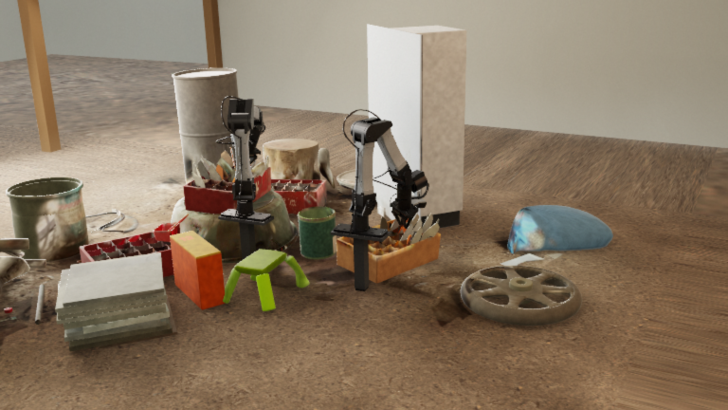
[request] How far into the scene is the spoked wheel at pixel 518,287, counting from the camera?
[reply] About 2.70 metres.
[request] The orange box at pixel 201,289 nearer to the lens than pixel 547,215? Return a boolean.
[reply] true
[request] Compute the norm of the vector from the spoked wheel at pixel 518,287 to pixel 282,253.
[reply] 0.89 metres
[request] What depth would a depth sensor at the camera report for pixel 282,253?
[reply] Somewhere near 2.86 metres.
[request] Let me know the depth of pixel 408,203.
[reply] Approximately 2.91 metres.
